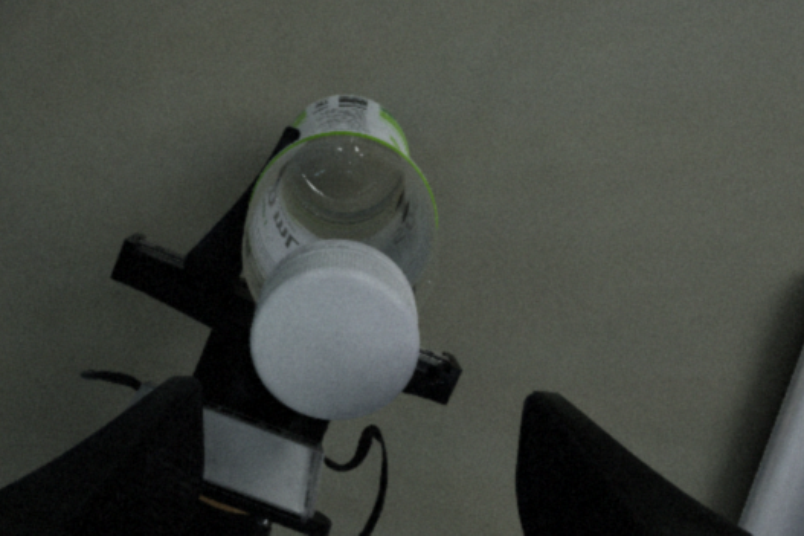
From the image, the width of the white bottle cap is estimated at 38 mm.
The depth of the white bottle cap is 141 mm.
